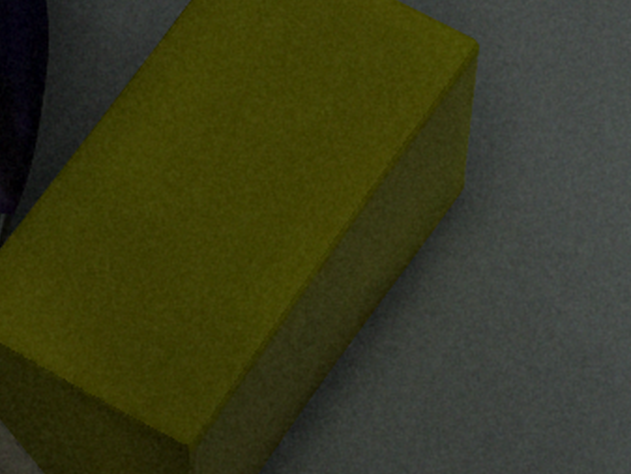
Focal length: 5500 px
The point at (203, 343) is how far from the yellow block at (221, 293)? Answer: 0.6 centimetres.
The point at (285, 216) is how far from the point at (92, 192)? Answer: 2.0 centimetres.
The point at (30, 165) is how far from the point at (498, 356)? Answer: 5.5 centimetres.
